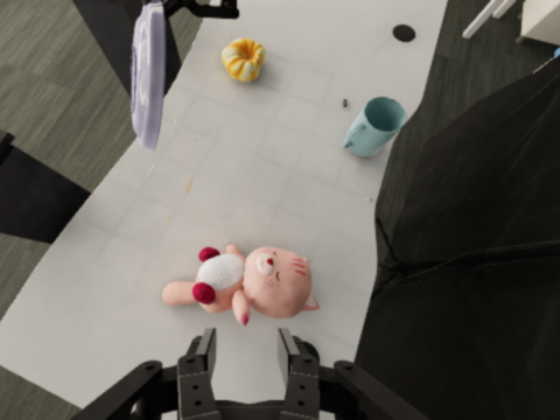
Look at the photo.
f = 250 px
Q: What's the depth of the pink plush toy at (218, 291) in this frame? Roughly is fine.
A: Around 37 cm.
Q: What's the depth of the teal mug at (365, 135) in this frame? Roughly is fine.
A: Around 51 cm.
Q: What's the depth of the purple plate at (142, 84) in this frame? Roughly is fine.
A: Around 27 cm.
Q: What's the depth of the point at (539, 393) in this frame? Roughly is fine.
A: Around 50 cm.
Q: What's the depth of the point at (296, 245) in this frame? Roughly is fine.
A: Around 50 cm.
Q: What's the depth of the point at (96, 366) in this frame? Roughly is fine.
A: Around 38 cm.
